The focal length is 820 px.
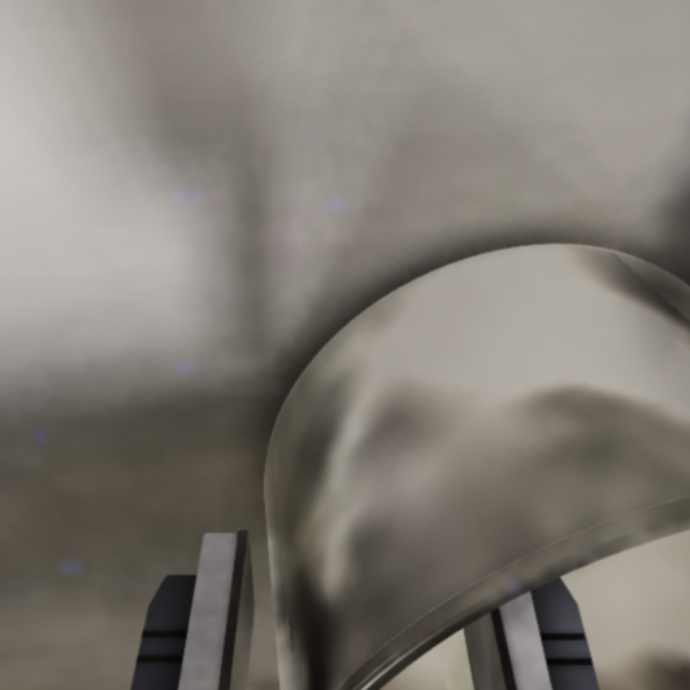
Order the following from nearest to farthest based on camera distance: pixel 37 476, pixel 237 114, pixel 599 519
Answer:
pixel 599 519, pixel 237 114, pixel 37 476

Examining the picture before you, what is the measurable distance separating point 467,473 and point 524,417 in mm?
10

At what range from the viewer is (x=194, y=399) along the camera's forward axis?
0.476 feet

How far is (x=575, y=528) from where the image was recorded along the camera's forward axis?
83 millimetres

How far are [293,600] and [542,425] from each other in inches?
1.67

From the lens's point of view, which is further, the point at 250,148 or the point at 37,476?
the point at 37,476

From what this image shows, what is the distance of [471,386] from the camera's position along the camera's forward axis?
0.11m

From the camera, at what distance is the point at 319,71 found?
4.61 inches

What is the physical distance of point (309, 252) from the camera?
0.437ft

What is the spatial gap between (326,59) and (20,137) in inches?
1.71

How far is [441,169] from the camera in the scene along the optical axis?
0.424 ft

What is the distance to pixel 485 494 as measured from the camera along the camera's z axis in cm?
9.2

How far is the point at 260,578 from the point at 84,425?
0.06m

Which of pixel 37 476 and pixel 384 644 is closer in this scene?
pixel 384 644

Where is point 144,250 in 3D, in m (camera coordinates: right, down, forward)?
(-0.031, -0.015, 0.127)

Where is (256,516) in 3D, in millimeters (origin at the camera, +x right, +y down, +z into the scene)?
(-18, 35, 165)

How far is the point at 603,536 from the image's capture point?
0.08 metres

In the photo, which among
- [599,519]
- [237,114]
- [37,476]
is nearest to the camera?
[599,519]

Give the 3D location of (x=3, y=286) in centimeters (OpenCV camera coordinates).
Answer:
(-5.3, -0.9, 12.6)

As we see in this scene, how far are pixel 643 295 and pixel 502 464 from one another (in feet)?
0.14

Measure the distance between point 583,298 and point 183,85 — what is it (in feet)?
0.21

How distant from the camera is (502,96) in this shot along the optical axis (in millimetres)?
125
